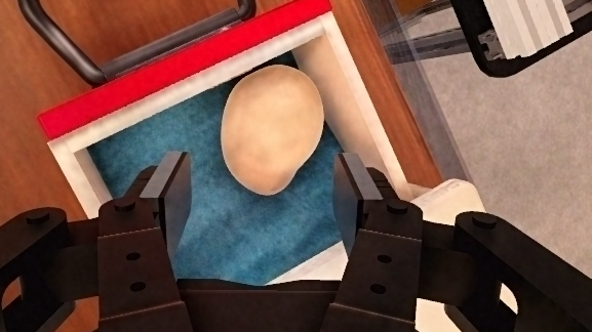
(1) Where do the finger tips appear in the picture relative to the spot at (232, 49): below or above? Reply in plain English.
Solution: The finger tips appear below the spot at (232, 49) in the picture.
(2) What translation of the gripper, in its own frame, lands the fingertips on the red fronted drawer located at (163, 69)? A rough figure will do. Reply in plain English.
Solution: Using the gripper's own axes, the move from the fingertips to the red fronted drawer located at (163, 69) is 3 cm left, 4 cm up and 2 cm forward.
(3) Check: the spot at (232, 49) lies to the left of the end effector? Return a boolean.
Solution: true
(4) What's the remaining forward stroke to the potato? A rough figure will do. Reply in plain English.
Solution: The approach-axis offset between the TCP and the potato is 3 cm.
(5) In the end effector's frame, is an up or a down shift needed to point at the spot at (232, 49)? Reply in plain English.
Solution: In the tool frame, the vertical direction toward the spot at (232, 49) is up.
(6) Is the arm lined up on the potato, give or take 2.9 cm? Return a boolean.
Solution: true
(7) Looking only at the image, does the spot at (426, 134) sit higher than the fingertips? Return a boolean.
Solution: True.
